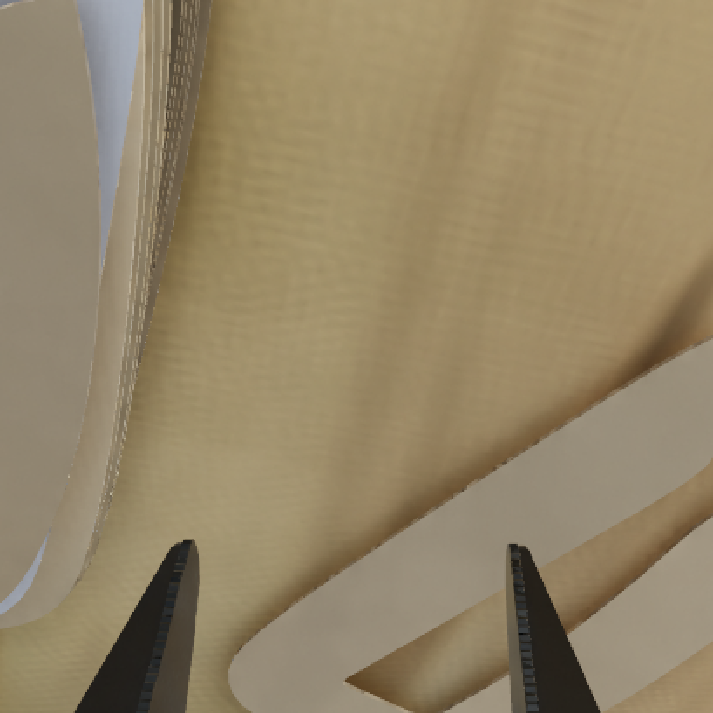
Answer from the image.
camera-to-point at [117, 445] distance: 156 mm
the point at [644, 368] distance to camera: 157 mm
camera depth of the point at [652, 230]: 142 mm
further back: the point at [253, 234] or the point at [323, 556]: the point at [323, 556]
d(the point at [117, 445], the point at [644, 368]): 77 mm
